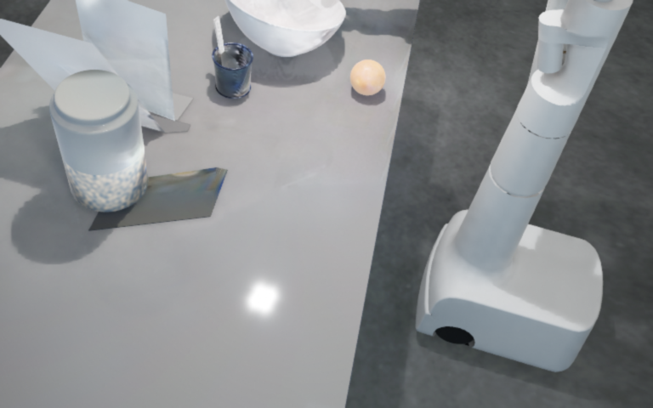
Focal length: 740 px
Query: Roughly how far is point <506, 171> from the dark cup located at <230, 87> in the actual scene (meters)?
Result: 0.72
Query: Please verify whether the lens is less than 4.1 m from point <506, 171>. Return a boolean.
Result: True
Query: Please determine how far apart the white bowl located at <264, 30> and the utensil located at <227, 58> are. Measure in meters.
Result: 0.11
